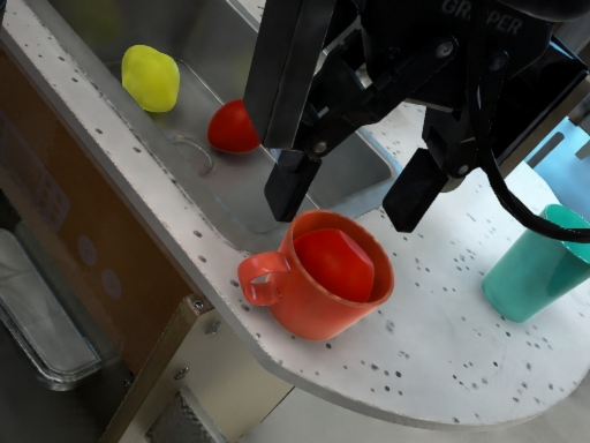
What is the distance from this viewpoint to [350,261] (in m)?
0.29

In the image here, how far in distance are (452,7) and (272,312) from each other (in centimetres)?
16.2

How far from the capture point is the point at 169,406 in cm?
39.6

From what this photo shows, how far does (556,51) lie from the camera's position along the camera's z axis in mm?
248

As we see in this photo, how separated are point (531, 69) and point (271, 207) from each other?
12.1 centimetres

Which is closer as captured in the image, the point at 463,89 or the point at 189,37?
the point at 463,89

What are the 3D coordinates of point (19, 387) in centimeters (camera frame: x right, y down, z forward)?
(-21.5, 12.9, 48.9)

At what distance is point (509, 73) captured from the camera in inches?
9.62

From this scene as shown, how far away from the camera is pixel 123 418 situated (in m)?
0.37

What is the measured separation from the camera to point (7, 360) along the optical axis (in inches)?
19.30

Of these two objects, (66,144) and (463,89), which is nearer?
(463,89)

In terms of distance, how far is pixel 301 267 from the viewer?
278 millimetres

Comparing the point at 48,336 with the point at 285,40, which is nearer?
the point at 285,40

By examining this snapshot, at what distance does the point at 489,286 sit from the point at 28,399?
354 millimetres

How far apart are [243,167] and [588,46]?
30.7 centimetres

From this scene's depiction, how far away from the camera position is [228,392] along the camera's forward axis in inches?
20.73

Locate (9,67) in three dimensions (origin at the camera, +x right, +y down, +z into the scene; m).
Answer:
(-0.164, -0.088, 0.360)
